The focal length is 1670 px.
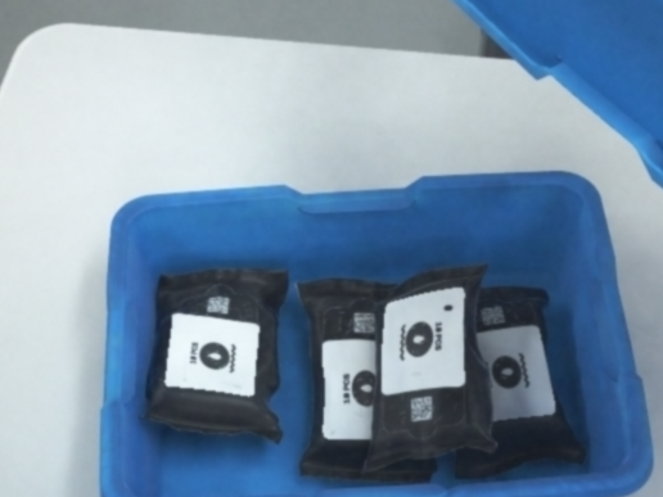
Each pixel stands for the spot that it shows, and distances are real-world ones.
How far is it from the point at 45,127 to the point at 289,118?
18.0cm

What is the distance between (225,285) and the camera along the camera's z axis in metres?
1.089

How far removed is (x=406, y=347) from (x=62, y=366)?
9.39 inches

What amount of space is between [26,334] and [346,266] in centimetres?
21.9

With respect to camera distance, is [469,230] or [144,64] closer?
[469,230]

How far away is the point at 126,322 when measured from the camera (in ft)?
3.388

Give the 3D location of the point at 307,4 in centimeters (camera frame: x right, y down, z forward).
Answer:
(-3.4, -35.1, 239.7)

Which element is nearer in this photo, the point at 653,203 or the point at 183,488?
the point at 183,488

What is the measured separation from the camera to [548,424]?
1.025m

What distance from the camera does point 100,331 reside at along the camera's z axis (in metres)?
1.115

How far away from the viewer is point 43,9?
2405 millimetres

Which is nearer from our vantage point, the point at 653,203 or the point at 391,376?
the point at 391,376

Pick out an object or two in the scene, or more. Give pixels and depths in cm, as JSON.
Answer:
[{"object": "black packet", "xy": [428, 409], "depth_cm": 99.5}]

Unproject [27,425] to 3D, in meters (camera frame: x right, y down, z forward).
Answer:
(-0.195, 0.114, 1.071)

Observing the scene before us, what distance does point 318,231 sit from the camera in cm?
110.2

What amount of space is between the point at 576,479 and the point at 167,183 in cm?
39.8

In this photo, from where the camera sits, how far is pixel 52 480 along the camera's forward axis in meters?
1.046

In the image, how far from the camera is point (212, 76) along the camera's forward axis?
1.257 metres
